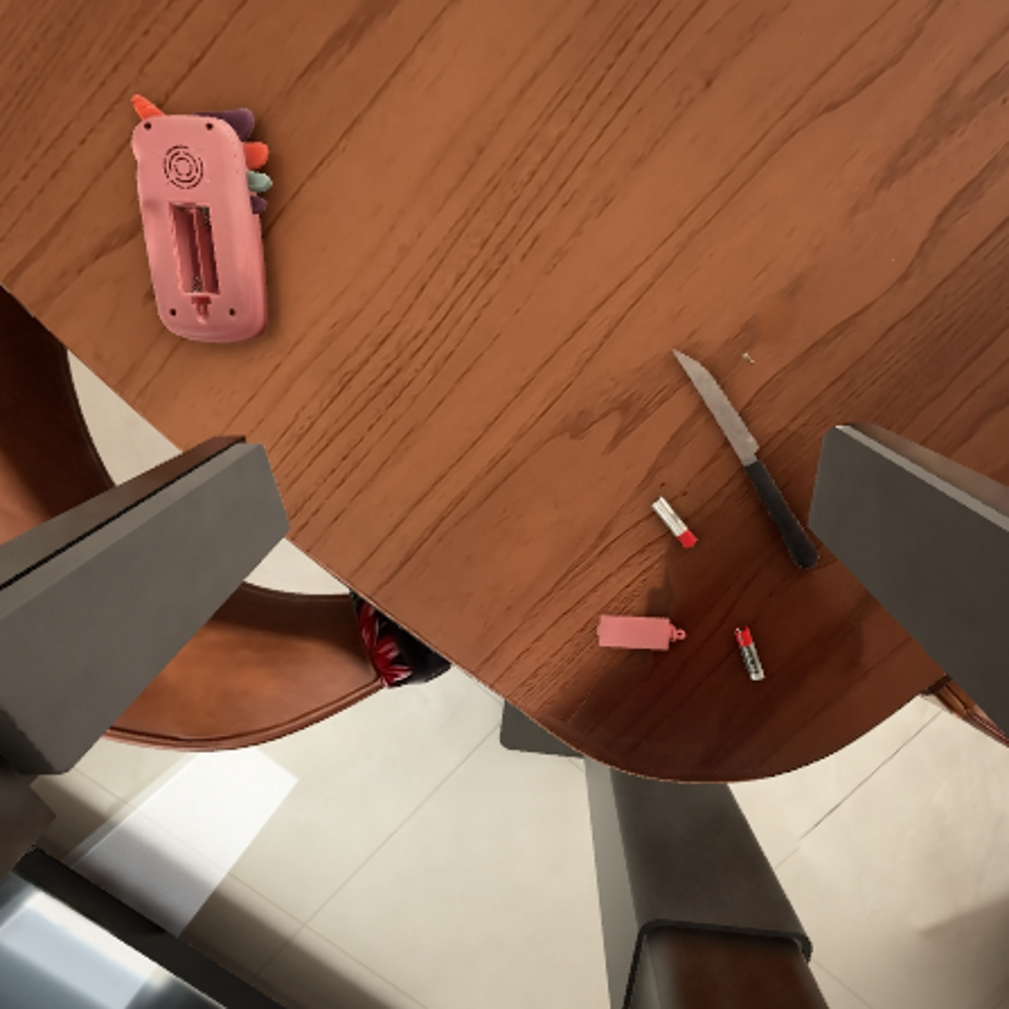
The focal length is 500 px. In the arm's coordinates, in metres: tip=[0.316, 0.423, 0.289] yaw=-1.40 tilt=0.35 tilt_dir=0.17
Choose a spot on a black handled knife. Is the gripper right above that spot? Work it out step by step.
Black handled knife: pixel (733, 429)
Spot straight below the gripper: (549, 455)
Offset right in the image ≈ 0.135 m
Offset up in the image ≈ 0.015 m
Image right, in the arm's axes = (cos(yaw), sin(yaw)) = (cos(-1.40), sin(-1.40)) = (0.170, -0.985)
Image up, in the arm's axes = (-sin(yaw), cos(yaw)) = (0.985, 0.170)
Move = offset right × image right + offset up × image up = 0.135 × (0.170, -0.985) + 0.015 × (0.985, 0.170) = (0.038, -0.130) m
Target = tip + move = (0.316, 0.423) + (0.038, -0.130) = (0.354, 0.293) m
Length of the move = √(0.038² + (-0.130)²) = 0.135 m
Lined up (within 0.02 m)? 0.135 ≥ 0.02, so no
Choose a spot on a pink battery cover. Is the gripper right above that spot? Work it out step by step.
Pink battery cover: pixel (609, 627)
Spot straight below the gripper: (549, 455)
Offset right in the image ≈ 0.043 m
Offset up in the image ≈ -0.134 m
Image right, in the arm's axes = (cos(yaw), sin(yaw)) = (cos(-1.40), sin(-1.40)) = (0.170, -0.985)
Image up, in the arm's axes = (-sin(yaw), cos(yaw)) = (0.985, 0.170)
Move = offset right × image right + offset up × image up = 0.043 × (0.170, -0.985) + (-0.134) × (0.985, 0.170) = (-0.125, -0.065) m
Target = tip + move = (0.316, 0.423) + (-0.125, -0.065) = (0.191, 0.358) m
Length of the move = √((-0.125)² + (-0.065)²) = 0.141 m
Lined up (within 0.02 m)? 0.141 ≥ 0.02, so no
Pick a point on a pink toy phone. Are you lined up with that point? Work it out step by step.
Pink toy phone: pixel (192, 235)
Spot straight below the gripper: (549, 455)
Offset right in the image ≈ -0.229 m
Offset up in the image ≈ 0.147 m
Image right, in the arm's axes = (cos(yaw), sin(yaw)) = (cos(-1.40), sin(-1.40)) = (0.170, -0.985)
Image up, in the arm's axes = (-sin(yaw), cos(yaw)) = (0.985, 0.170)
Move = offset right × image right + offset up × image up = -0.229 × (0.170, -0.985) + 0.147 × (0.985, 0.170) = (0.106, 0.251) m
Target = tip + move = (0.316, 0.423) + (0.106, 0.251) = (0.422, 0.674) m
Length of the move = √(0.106² + 0.251²) = 0.272 m
Lined up (within 0.02 m)? 0.272 ≥ 0.02, so no
